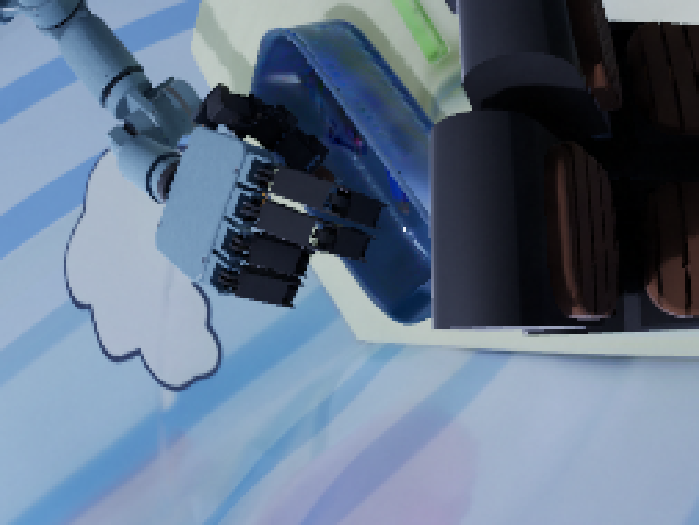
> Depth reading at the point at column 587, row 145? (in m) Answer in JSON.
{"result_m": 0.060}
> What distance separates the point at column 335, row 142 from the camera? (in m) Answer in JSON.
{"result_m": 0.479}
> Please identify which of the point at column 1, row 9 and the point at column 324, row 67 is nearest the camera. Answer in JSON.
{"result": "point at column 324, row 67"}
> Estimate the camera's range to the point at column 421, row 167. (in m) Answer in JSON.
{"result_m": 0.325}
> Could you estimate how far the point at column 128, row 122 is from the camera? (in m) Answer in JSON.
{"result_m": 0.501}
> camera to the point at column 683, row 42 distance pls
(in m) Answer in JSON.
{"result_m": 0.053}
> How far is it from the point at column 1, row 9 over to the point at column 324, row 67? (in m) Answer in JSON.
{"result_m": 0.457}
